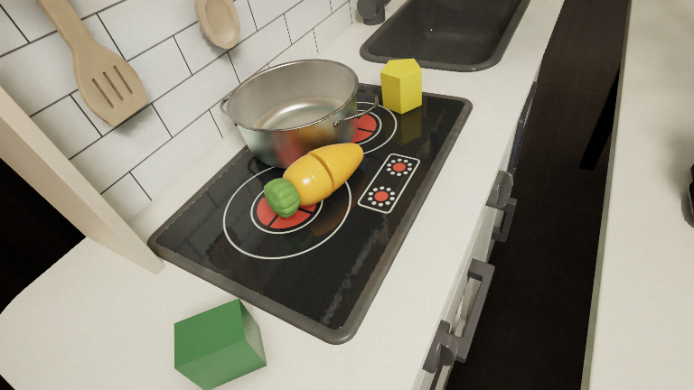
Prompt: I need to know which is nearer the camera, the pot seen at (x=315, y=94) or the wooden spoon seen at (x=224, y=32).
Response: wooden spoon

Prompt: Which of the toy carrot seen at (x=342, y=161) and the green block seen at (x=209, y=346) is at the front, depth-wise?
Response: green block

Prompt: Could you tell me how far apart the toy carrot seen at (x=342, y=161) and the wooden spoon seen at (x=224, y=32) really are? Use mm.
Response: 168

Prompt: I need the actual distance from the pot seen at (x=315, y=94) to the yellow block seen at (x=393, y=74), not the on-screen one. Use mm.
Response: 90

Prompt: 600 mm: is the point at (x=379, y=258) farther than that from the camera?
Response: Nope

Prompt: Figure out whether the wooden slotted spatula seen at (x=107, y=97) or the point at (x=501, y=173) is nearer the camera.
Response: wooden slotted spatula seen at (x=107, y=97)

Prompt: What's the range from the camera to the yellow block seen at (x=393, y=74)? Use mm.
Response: 347

